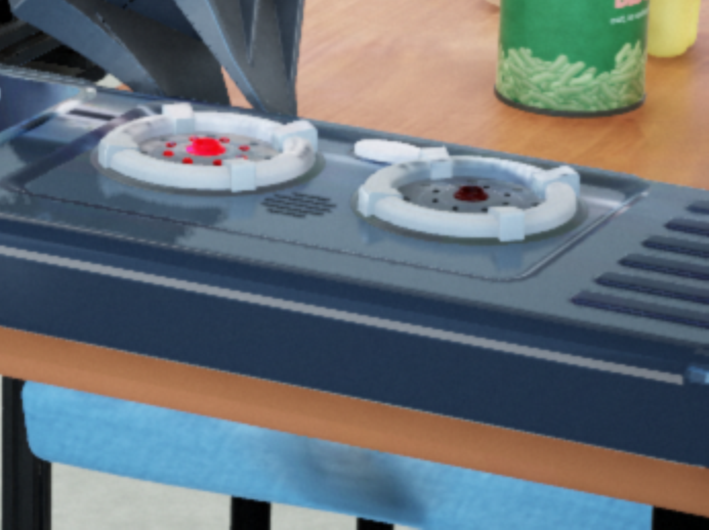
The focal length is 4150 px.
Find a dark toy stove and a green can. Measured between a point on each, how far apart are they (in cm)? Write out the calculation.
Dark toy stove: pixel (597, 307), depth ≈ 147.9 cm
Green can: pixel (548, 33), depth ≈ 182.8 cm
Difference in the image plane ≈ 11.3 cm
Depth difference = 182.8 − 147.9 = 34.9 cm
Distance = √(difference in the image plane² + depth difference²) = √(11.3² + 34.9²) = 36.7 cm
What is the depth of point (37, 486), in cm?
217.0
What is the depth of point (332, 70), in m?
1.900
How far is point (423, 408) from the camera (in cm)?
149.5
